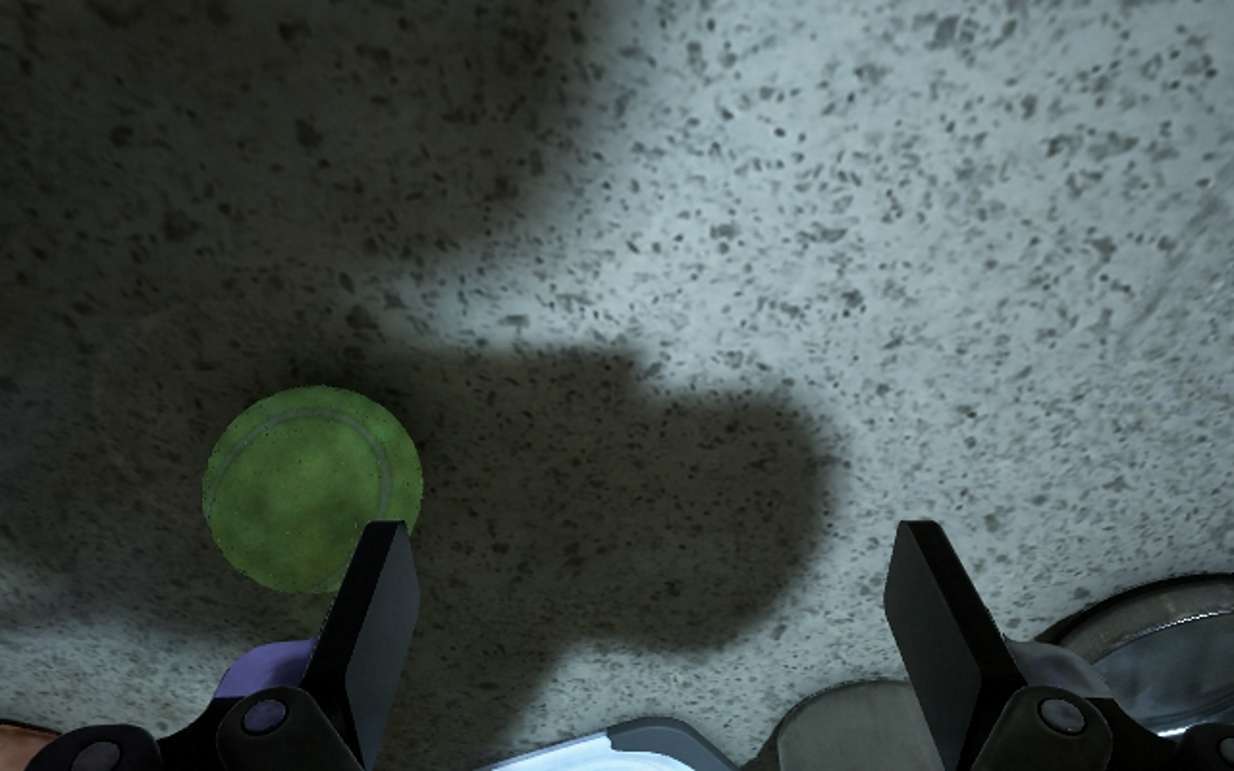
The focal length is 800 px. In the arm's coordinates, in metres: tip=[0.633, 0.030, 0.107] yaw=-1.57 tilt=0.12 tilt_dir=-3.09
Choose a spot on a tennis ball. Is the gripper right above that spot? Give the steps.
Tennis ball: pixel (265, 477)
Going straight down, the gripper lands at: (633, 256)
Gap right in the picture ≈ -0.105 m
Gap up in the picture ≈ -0.041 m
Picture right, in the arm's axes = (cos(yaw), sin(yaw)) = (cos(-1.57), sin(-1.57)) = (0.001, -1.000)
Picture up, in the arm's axes = (-sin(yaw), cos(yaw)) = (1.000, 0.001)
Move = gap right × picture right + gap up × picture up = -0.105 × (0.001, -1.000) + (-0.041) × (1.000, 0.001) = (-0.041, 0.105) m
Target = tip + move = (0.633, 0.030) + (-0.041, 0.105) = (0.592, 0.135) m
Length of the move = √((-0.041)² + 0.105²) = 0.113 m
Lined up (within 0.02 m)? 0.113 ≥ 0.02, so no
